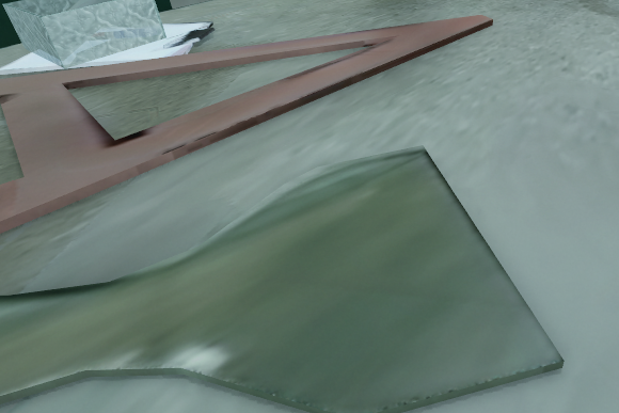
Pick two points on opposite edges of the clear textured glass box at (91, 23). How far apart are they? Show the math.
Real size ≈ 18.5 cm
Opposite edges: (20, 38), (157, 11)
Apparent size = √((157 - 20)² + (38 - 11)²) = 140 px
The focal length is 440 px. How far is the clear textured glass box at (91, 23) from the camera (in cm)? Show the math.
Depth = focal length · real size / apparent size = 440 · 18.5 / 140 = 58.1 cm
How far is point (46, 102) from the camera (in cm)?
44.0
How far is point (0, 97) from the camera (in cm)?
46.0
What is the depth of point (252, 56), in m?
0.519
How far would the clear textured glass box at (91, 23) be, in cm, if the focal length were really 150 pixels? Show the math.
Depth = focal length · real size / apparent size = 150 · 18.5 / 140 = 19.8 cm
